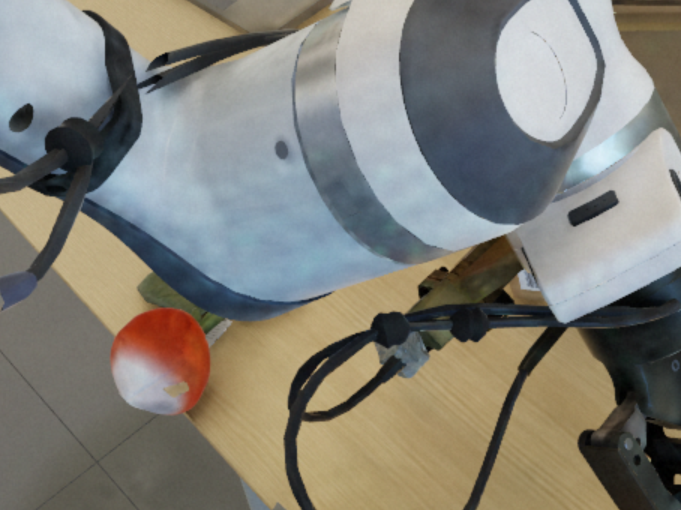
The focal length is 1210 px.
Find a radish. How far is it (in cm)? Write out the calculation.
Location: (152, 377)
Opposite edges: (121, 329), (209, 368)
Apparent size = √((209 - 121)² + (368 - 329)²) = 96 px
Actual size ≈ 6.9 cm
Depth = focal length × actual size / apparent size = 1210 × 6.9 / 96 = 87.0 cm
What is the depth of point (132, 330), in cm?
88.1
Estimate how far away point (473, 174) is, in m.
0.39
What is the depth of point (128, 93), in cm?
41.8
